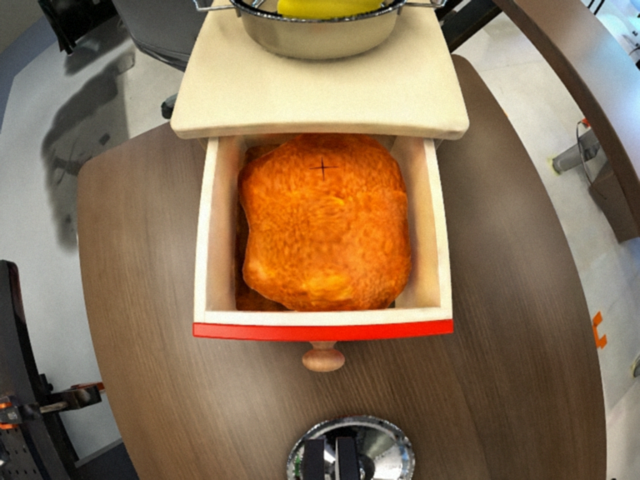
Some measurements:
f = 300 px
What lateral and vertical jog brings the TCP onto the line toward the silver pot at (281, 39)? Answer: 23 millimeters left, 171 millimeters up.
Give the end-effector-frame move to the spot at (472, 158), all three parts. Answer: 134 millimeters right, 120 millimeters up, 180 millimeters forward.
Distance between end-effector fingertips and the spot at (135, 219)? Answer: 237 millimeters.
In the wrist view, how should the gripper be shifted to sit in line with the spot at (360, 88)? Answer: 15 millimeters right, 146 millimeters up.
How far should the end effector advance along its axis to be level with the silver pot at (281, 39)? Answer: 66 millimeters.
The spot at (360, 88) is how far from the camera? Answer: 134 millimeters.
